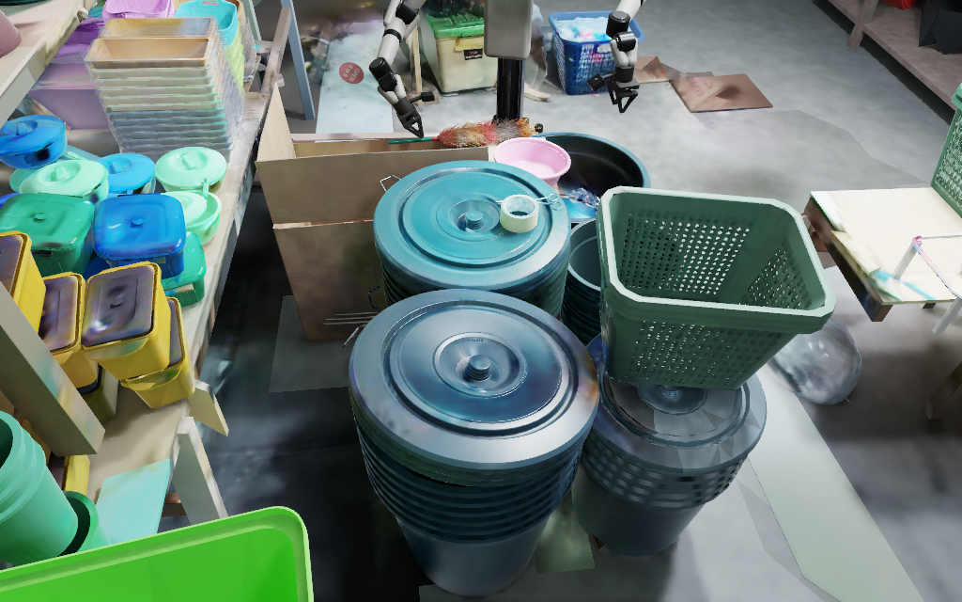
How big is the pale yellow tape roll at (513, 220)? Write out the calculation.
Physical size ≈ 10.4 cm
Opposite edges: (517, 233), (520, 194)
Size in pixels = √((520 − 517)² + (233 − 194)²) = 39 px
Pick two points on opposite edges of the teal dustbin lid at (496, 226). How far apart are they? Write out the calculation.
Physical size ≈ 50.3 cm
Opposite edges: (373, 220), (571, 230)
Size in pixels = √((571 − 373)² + (230 − 220)²) = 198 px
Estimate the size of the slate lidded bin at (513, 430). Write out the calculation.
Physical size ≈ 49.1 cm
Opposite edges: (350, 356), (598, 405)
Size in pixels = √((598 − 350)² + (405 − 356)²) = 253 px
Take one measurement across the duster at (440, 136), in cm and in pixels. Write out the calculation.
Physical size ≈ 51.6 cm
Opposite edges: (388, 141), (534, 128)
Size in pixels = √((534 − 388)² + (141 − 128)²) = 147 px
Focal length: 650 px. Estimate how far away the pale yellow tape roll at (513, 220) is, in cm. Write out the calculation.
Distance = focal length × physical size / size in pixels = 650 × 10.4 / 39 = 173.3 cm
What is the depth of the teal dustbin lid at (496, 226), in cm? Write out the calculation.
Distance = focal length × physical size / size in pixels = 650 × 50.3 / 198 = 165.1 cm
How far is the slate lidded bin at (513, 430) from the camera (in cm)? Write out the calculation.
Distance = focal length × physical size / size in pixels = 650 × 49.1 / 253 = 126.1 cm
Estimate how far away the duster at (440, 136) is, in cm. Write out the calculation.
Distance = focal length × physical size / size in pixels = 650 × 51.6 / 147 = 228.2 cm
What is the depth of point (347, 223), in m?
1.974
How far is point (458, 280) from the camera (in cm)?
152.2
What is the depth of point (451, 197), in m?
1.729
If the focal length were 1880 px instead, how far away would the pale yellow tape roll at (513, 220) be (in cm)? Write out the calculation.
Distance = focal length × physical size / size in pixels = 1880 × 10.4 / 39 = 501.3 cm
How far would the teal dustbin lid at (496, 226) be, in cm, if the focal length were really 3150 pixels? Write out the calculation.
Distance = focal length × physical size / size in pixels = 3150 × 50.3 / 198 = 800.2 cm
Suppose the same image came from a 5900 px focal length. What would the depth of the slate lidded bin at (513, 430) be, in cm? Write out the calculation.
Distance = focal length × physical size / size in pixels = 5900 × 49.1 / 253 = 1145.0 cm
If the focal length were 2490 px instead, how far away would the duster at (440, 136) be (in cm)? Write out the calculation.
Distance = focal length × physical size / size in pixels = 2490 × 51.6 / 147 = 874.0 cm
